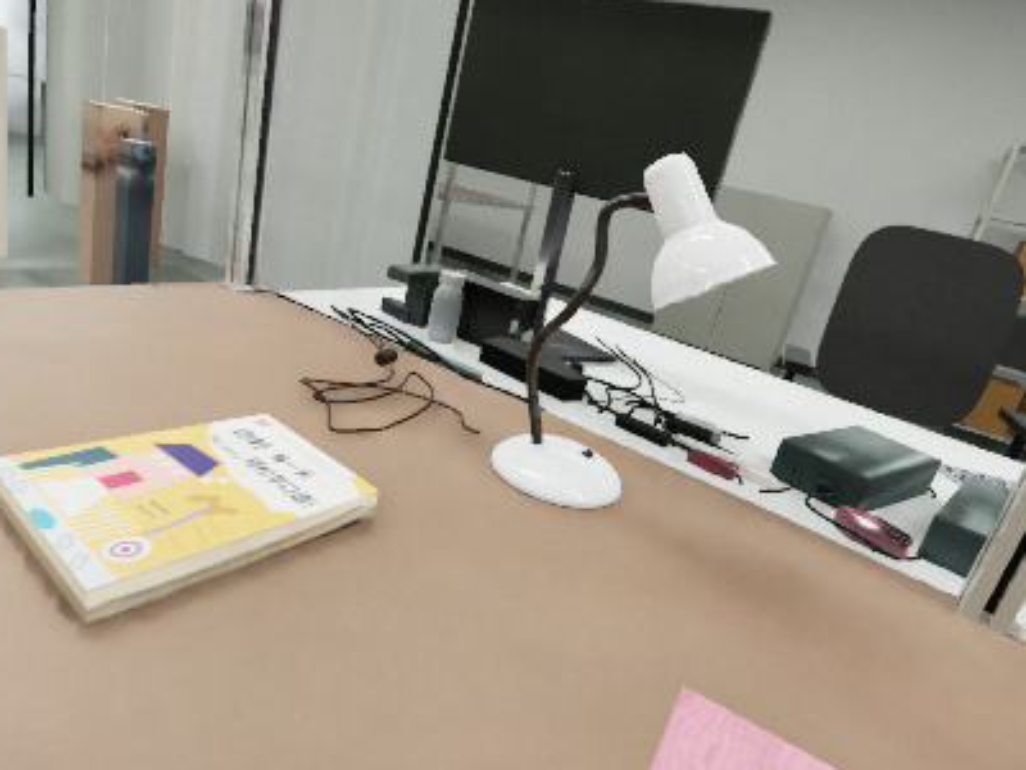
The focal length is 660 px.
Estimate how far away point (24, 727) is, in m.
0.324
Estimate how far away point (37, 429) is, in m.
0.579
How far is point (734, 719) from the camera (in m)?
0.302
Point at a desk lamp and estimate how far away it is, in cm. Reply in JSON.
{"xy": [686, 260], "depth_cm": 55.6}
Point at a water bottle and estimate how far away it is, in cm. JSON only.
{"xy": [445, 329], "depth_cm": 110.1}
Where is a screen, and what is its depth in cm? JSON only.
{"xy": [547, 73], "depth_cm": 112.2}
